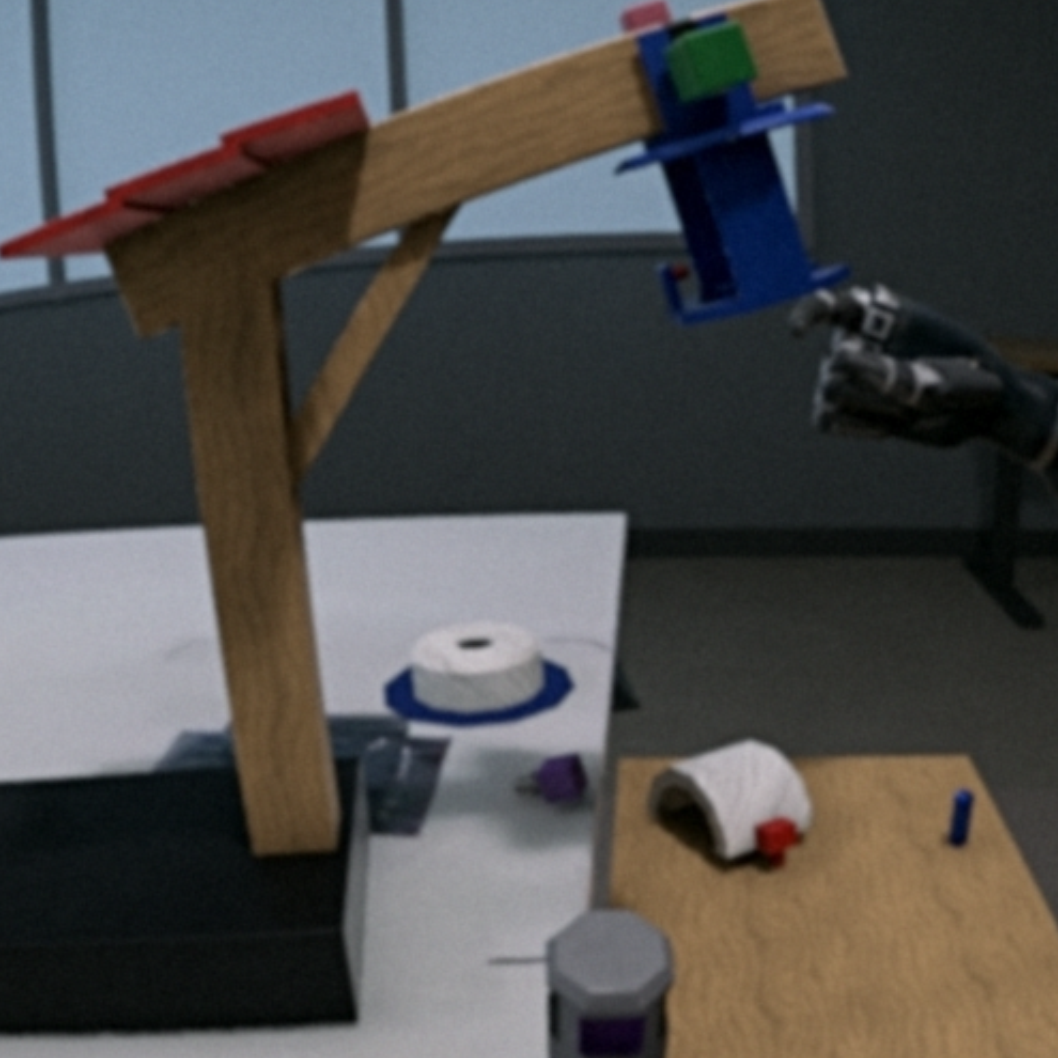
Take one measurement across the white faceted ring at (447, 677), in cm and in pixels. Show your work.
Actual size ~ 10.5 cm
Edge pixels: (382, 684), (561, 666)
Size in pixels = sqrt((561 - 382)**2 + (684 - 666)**2) = 180 px
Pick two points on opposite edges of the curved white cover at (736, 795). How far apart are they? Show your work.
Actual size ~ 8.1 cm
Edge pixels: (675, 764), (801, 829)
Size in pixels = sqrt((801 - 675)**2 + (829 - 764)**2) = 142 px
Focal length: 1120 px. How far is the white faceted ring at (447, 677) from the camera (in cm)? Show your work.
Depth = focal length * actual size / size in pixels = 1120 * 10.5 / 180 = 65.3 cm
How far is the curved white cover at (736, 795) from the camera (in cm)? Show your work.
Depth = focal length * actual size / size in pixels = 1120 * 8.1 / 142 = 63.9 cm
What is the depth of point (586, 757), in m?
0.55
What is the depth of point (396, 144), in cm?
31.2
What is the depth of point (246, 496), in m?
0.35
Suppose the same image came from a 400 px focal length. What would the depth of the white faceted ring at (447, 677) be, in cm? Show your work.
Depth = focal length * actual size / size in pixels = 400 * 10.5 / 180 = 23.3 cm
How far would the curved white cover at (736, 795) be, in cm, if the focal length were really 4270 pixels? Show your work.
Depth = focal length * actual size / size in pixels = 4270 * 8.1 / 142 = 243.6 cm
